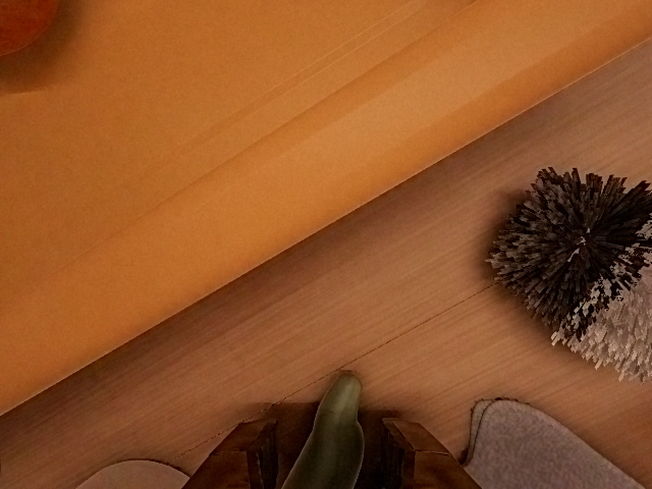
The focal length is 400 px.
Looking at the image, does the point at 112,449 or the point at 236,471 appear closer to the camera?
the point at 236,471

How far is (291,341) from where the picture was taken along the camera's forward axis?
0.617 feet

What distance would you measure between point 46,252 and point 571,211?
22.3cm

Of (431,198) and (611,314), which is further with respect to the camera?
(431,198)

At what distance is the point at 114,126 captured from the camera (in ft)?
0.590

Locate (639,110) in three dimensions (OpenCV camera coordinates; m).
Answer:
(0.124, -0.053, 0.160)

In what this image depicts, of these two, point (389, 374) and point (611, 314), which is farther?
point (389, 374)

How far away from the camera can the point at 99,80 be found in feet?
0.584

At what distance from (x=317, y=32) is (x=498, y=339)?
0.152 m

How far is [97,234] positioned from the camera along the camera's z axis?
0.617ft

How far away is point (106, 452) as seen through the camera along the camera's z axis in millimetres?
206

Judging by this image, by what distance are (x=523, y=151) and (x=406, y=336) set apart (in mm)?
93

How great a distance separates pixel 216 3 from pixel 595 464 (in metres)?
0.253

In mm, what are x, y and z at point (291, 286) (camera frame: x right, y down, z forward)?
(-16, 19, 185)

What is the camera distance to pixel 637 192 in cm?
12.8

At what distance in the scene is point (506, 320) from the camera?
0.578ft

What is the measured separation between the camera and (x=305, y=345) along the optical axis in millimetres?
187
